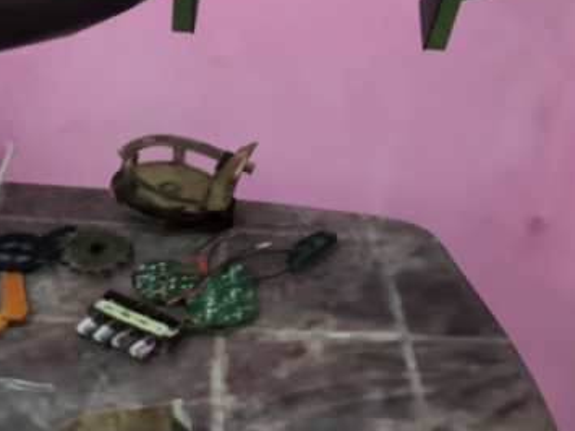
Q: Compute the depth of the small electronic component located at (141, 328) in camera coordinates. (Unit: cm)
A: Around 86 cm.
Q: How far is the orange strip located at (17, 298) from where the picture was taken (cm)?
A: Looks like 88 cm.
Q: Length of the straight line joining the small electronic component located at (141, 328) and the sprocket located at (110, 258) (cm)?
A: Somewhere around 11 cm.
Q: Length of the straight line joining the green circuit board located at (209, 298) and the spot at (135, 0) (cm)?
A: The distance is about 64 cm.
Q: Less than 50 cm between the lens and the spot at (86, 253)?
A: no
